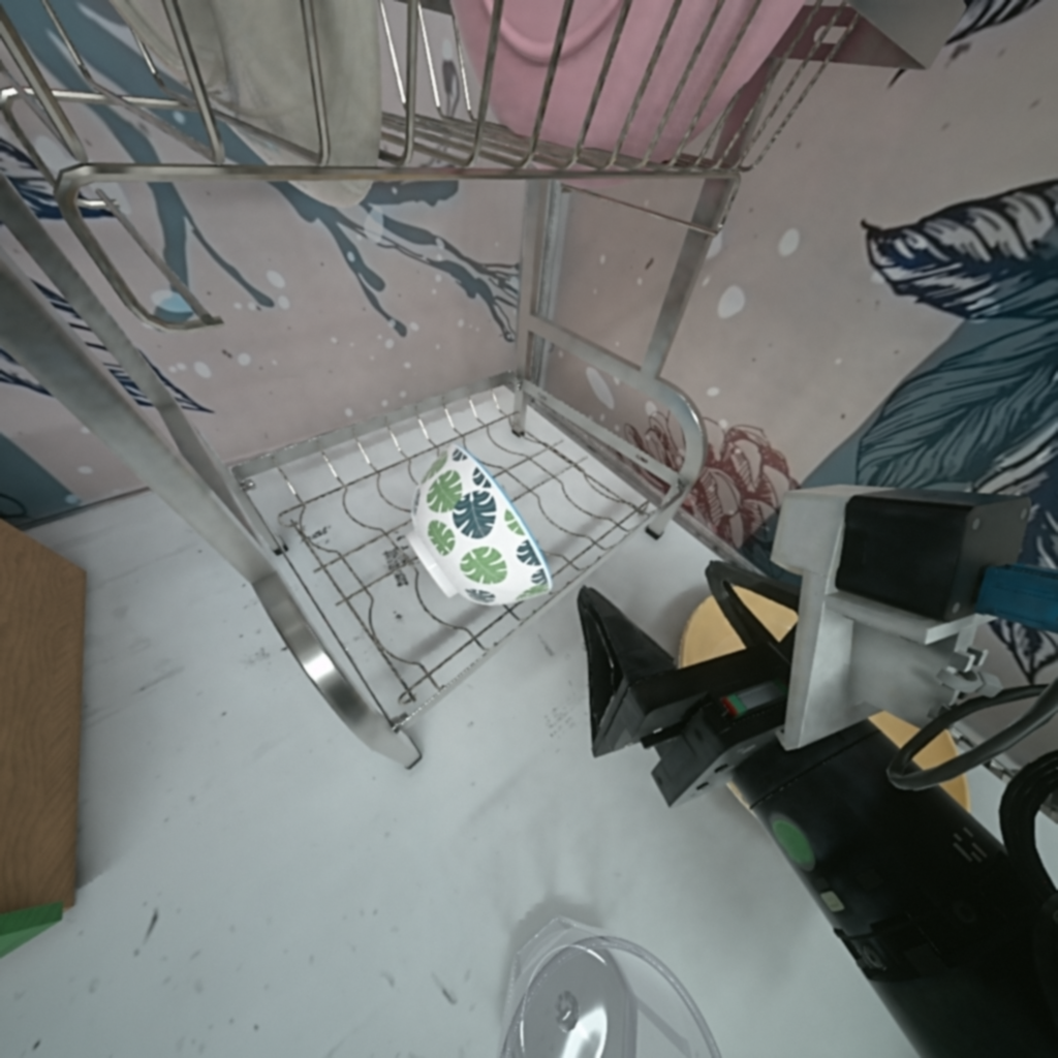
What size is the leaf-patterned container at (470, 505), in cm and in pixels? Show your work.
True span ~ 9.6 cm
Opposite edges: (426, 472), (513, 602)
Span in pixels = sqrt((513 - 426)**2 + (602 - 472)**2) = 156 px
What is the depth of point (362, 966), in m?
0.18
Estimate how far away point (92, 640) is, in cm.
26.7
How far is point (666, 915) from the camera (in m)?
0.21
